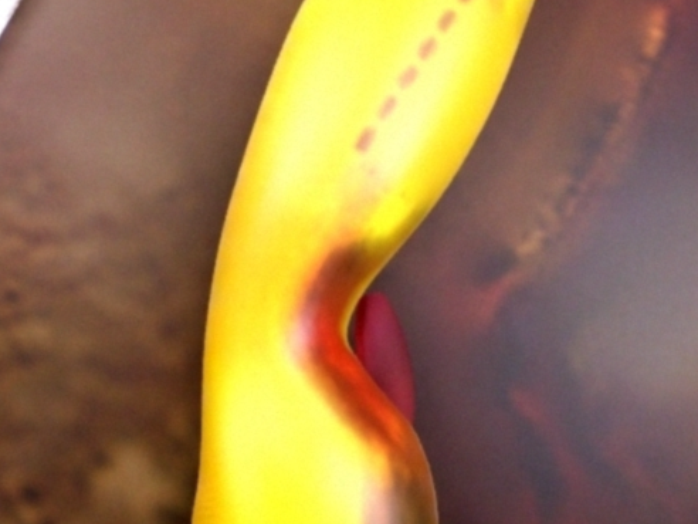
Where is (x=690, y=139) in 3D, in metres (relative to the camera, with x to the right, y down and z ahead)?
(0.090, -0.032, 0.155)

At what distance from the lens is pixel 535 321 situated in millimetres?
143

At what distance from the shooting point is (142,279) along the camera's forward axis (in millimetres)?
147

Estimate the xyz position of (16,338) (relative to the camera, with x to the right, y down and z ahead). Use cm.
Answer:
(-8.3, 1.9, 14.4)

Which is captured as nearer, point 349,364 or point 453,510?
point 349,364

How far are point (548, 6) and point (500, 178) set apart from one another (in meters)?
0.054

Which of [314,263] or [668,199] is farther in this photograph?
[668,199]

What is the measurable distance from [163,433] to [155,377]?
0.014 metres

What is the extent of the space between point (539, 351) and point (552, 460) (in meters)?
0.026

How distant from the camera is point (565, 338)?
142 mm

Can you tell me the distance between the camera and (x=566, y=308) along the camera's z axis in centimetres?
14.4

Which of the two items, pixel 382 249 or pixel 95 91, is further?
pixel 95 91

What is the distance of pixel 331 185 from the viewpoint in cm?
10.8

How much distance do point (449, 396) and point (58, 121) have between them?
0.413 feet

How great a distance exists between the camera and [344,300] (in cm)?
11.3

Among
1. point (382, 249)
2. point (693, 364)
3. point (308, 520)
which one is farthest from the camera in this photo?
point (693, 364)

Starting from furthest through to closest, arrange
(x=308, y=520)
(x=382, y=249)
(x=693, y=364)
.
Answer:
(x=693, y=364)
(x=382, y=249)
(x=308, y=520)

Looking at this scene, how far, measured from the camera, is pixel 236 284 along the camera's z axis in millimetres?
109

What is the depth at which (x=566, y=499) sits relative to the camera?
13.3 centimetres

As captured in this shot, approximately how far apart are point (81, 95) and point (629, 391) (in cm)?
16.1

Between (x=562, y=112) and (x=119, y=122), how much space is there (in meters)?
0.119

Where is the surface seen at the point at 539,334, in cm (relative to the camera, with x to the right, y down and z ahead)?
(4.7, 1.8, 14.3)

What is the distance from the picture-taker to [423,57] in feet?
0.375
